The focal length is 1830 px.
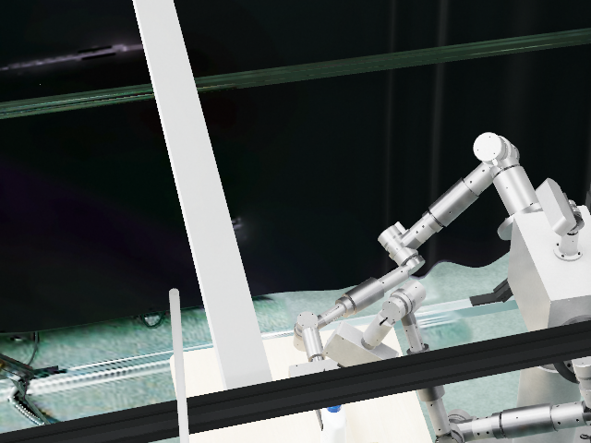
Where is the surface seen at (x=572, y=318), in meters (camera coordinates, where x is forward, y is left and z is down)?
(4.133, -0.625, 0.220)

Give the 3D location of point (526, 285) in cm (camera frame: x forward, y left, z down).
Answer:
(431.5, -54.6, 15.1)

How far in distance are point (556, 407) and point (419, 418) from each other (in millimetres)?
652

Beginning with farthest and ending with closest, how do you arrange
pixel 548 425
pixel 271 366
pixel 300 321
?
pixel 271 366, pixel 300 321, pixel 548 425

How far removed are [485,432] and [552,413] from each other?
6.40 inches

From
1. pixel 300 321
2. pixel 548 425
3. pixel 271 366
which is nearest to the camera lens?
pixel 548 425

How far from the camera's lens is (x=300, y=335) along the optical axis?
446.9 cm

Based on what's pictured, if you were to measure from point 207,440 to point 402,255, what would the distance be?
67.8 centimetres

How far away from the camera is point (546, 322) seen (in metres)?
4.195

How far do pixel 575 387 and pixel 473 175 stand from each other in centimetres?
58.6

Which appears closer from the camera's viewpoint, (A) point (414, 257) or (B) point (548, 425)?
(B) point (548, 425)

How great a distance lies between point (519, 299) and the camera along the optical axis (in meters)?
4.399

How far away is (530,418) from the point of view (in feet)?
13.184

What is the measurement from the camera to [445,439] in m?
4.066

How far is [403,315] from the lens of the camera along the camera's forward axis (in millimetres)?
3933

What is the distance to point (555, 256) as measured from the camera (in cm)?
424.0

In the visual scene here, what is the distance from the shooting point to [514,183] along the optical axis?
4469mm

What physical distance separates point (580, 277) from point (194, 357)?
1.106 metres

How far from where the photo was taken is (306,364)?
4.357 meters

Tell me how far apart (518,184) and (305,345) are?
0.654 metres

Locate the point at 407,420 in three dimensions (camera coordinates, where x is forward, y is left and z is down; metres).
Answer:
(4.601, -0.282, 0.501)

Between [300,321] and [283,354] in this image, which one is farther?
[283,354]

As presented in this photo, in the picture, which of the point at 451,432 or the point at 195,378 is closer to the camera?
the point at 451,432
